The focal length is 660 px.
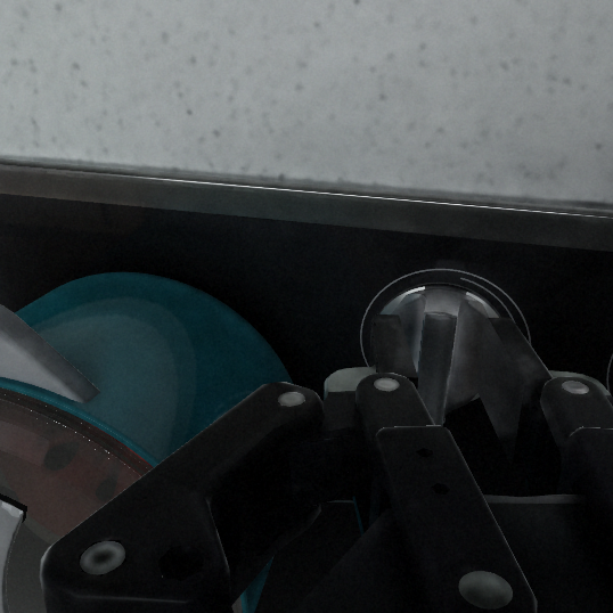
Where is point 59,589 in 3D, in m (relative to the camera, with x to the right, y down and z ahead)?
(-0.030, 0.034, 0.079)

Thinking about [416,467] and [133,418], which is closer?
[416,467]

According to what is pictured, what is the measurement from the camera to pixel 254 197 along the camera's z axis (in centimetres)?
19.9

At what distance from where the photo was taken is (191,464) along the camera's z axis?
0.10 metres

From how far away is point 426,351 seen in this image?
0.596 ft

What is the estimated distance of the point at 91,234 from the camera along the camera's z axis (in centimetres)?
21.9

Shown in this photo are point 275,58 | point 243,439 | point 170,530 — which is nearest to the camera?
point 170,530

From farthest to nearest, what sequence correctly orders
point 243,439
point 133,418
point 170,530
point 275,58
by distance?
point 275,58, point 133,418, point 243,439, point 170,530

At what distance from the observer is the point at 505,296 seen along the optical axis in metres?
0.19

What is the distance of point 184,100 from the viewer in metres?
0.20

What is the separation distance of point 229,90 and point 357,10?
0.04m

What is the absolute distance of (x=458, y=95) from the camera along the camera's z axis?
0.582 feet

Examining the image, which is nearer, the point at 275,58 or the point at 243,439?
the point at 243,439

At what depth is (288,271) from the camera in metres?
0.21

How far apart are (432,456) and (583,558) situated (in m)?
0.02

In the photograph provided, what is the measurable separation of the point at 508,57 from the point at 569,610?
138 mm

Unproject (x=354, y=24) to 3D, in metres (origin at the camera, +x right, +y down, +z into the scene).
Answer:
(0.013, -0.073, 0.177)

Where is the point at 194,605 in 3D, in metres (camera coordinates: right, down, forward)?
(-0.013, 0.036, 0.077)

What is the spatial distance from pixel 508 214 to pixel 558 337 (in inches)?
1.59

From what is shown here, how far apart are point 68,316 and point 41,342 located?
3.4 cm

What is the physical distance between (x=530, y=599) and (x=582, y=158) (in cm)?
13.5

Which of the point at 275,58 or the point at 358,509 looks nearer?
the point at 358,509

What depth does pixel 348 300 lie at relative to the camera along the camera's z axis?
205 millimetres
